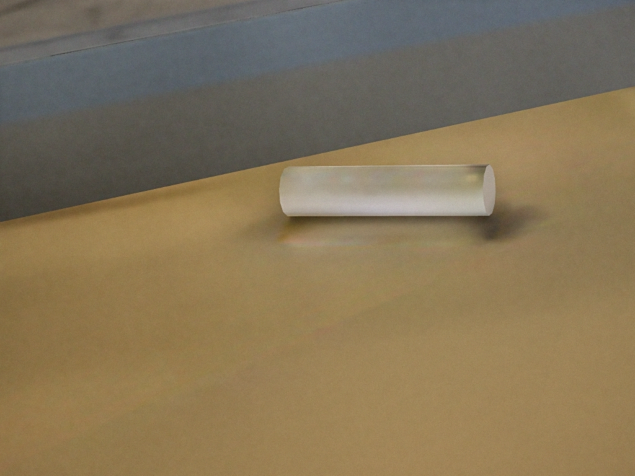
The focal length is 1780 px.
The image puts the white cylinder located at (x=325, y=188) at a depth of 19.3 inches.
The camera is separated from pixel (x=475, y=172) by 18.8 inches.
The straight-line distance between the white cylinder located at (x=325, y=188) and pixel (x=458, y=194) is 1.5 inches.
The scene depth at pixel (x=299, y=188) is 19.4 inches.
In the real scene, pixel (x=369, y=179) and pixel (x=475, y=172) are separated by 1.2 inches, point to point.
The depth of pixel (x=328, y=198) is 19.3 inches.
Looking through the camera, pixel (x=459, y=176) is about 18.8 inches away.
